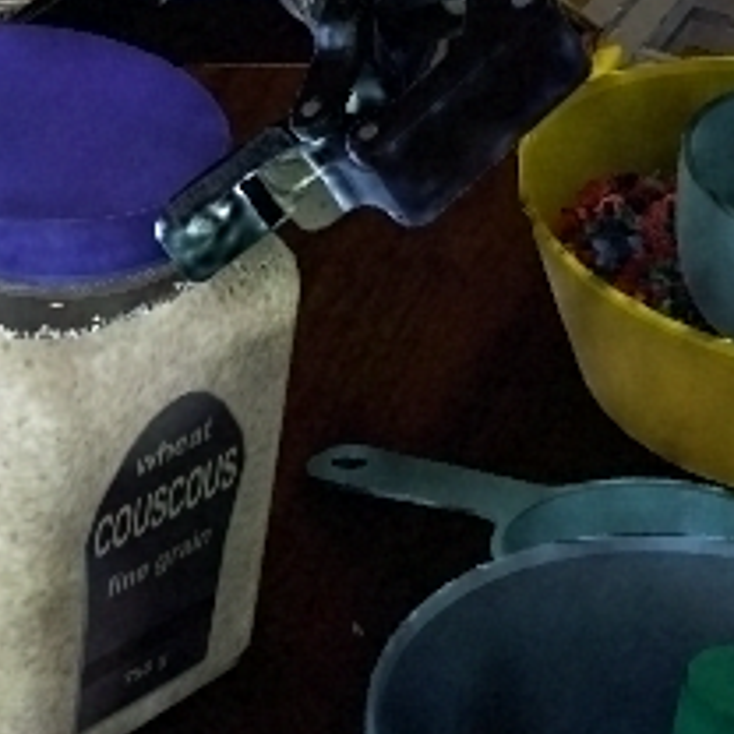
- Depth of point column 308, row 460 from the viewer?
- 1.077 m.
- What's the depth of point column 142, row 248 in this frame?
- 0.879 m.
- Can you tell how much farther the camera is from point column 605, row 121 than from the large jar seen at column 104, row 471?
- 0.254 m.
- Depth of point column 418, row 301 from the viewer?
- 1.155 m.
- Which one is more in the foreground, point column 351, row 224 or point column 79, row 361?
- Point column 79, row 361.
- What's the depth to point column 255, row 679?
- 0.992 m.
